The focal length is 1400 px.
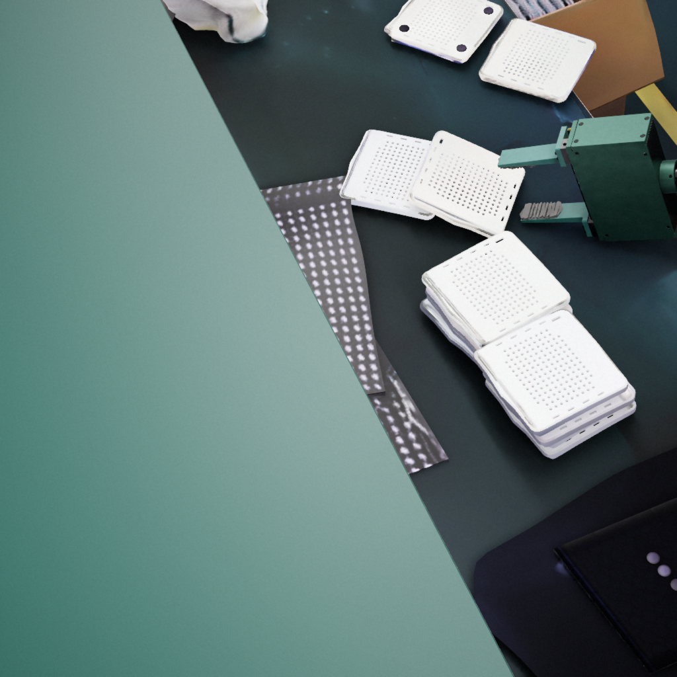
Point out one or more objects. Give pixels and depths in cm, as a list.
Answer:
- white perforated square (490, 159): 166.3 cm
- black flat rectangular slab (625, 574): 135.7 cm

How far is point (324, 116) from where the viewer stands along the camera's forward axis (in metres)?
1.762

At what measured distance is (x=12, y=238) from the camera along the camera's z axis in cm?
89.3

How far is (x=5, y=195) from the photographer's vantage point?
3.004 ft

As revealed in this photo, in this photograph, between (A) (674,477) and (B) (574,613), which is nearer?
(B) (574,613)

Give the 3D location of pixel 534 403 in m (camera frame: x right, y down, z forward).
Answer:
(0.196, 0.065, 1.402)

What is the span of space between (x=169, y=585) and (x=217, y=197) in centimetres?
27.6

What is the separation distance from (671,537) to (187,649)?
77.2 centimetres

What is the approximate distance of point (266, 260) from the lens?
2.865 ft

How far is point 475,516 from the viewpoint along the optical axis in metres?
1.416

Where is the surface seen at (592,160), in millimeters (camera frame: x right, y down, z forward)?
(274, -191, 1510)

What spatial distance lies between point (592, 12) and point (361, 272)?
0.886m

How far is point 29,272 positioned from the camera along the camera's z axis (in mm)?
876

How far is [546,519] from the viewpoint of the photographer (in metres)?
1.406

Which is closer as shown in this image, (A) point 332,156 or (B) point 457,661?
(B) point 457,661

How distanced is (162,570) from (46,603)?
0.063m

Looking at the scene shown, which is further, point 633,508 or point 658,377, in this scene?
point 658,377

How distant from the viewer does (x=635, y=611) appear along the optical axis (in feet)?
4.376
